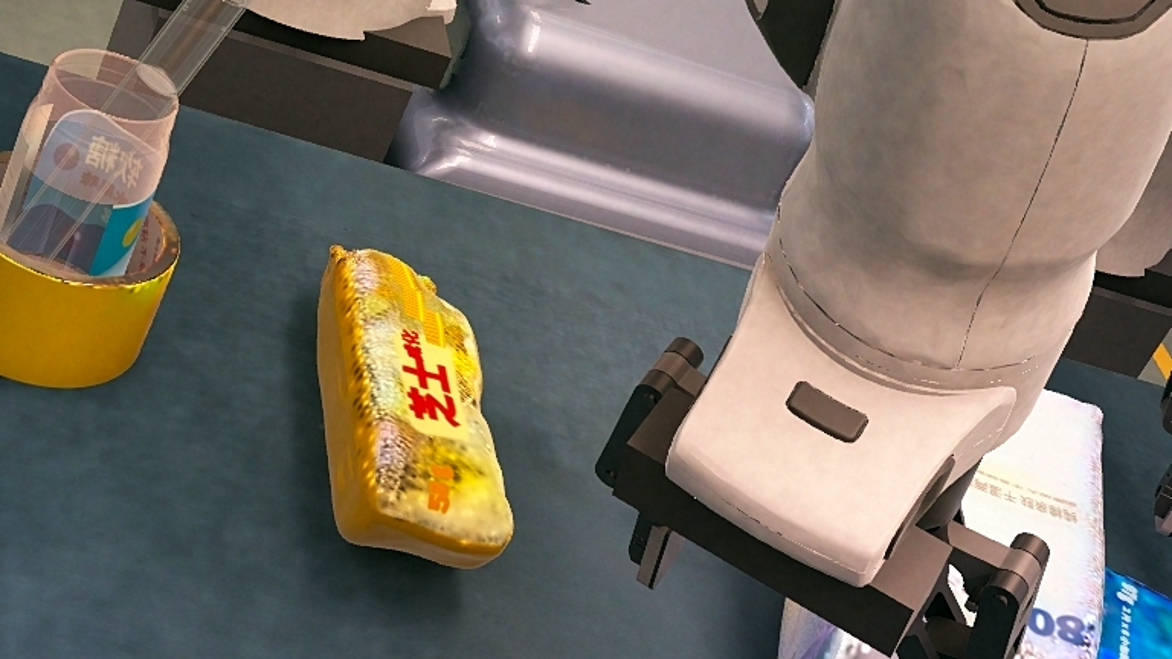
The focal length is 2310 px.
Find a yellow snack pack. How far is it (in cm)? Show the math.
Pixel: (379, 395)
Edge pixels: (323, 416), (480, 398)
Span in pixels = √((480 - 323)² + (416 - 398)²) = 158 px
Real span ≈ 6.4 cm
Depth = focal length × real span / span in pixels = 2310 × 6.4 / 158 = 93.6 cm
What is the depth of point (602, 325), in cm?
111.8
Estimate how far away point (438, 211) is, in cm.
114.3
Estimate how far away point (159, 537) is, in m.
0.862
